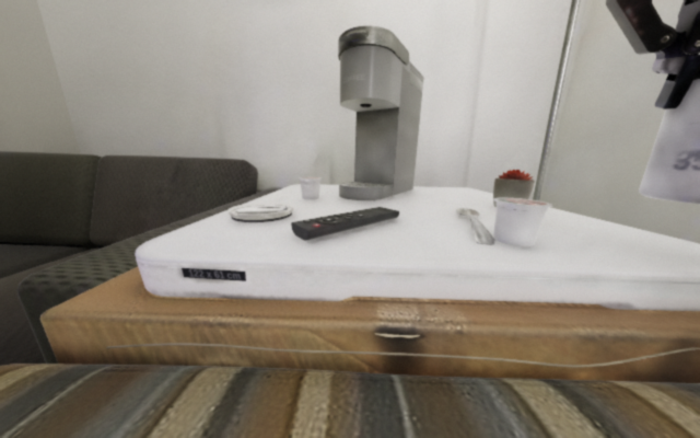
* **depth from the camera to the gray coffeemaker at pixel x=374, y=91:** 41 centimeters.
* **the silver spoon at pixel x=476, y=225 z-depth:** 27 centimeters.
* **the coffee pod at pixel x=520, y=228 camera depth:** 22 centimeters.
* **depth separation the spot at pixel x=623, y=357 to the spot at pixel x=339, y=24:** 64 centimeters.
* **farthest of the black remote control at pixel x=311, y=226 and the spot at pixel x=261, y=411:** The black remote control at pixel x=311, y=226.
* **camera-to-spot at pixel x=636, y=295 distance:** 18 centimeters.
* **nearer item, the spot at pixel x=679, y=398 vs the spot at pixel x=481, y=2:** The spot at pixel x=679, y=398.
